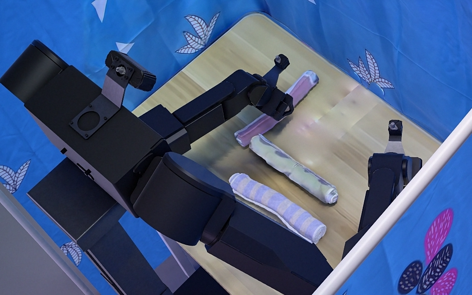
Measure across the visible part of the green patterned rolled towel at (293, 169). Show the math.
Actual size ≈ 4.3 cm
Edges: (288, 177), (299, 162)
Apparent size = √((299 - 288)² + (177 - 162)²) = 19 px
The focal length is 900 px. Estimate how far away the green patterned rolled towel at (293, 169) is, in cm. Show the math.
Depth = focal length · actual size / apparent size = 900 · 4.3 / 19 = 203.7 cm
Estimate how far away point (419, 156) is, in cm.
208.9
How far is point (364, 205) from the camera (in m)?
1.65
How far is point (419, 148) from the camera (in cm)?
210.0
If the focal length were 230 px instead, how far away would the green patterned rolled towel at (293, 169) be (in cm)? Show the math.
Depth = focal length · actual size / apparent size = 230 · 4.3 / 19 = 52.1 cm
